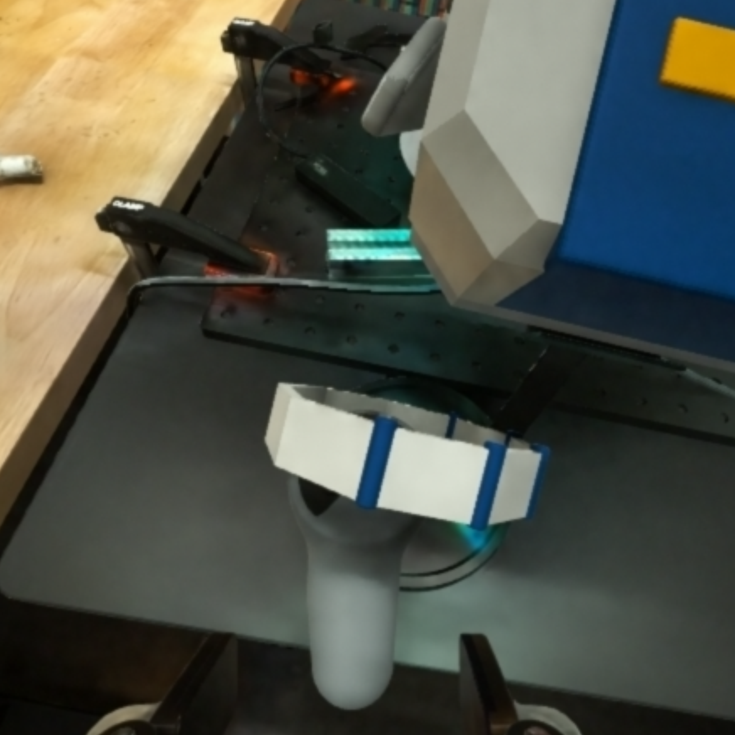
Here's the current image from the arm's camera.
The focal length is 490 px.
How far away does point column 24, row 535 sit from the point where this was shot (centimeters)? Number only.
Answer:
23.0
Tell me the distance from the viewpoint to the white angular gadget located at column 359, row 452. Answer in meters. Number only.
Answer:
0.122
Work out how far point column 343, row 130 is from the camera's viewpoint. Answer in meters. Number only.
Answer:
0.397
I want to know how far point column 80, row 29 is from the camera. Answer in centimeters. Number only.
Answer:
46.6
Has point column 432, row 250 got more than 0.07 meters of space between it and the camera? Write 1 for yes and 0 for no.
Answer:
1
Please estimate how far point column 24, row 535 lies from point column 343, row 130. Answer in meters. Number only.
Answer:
0.346
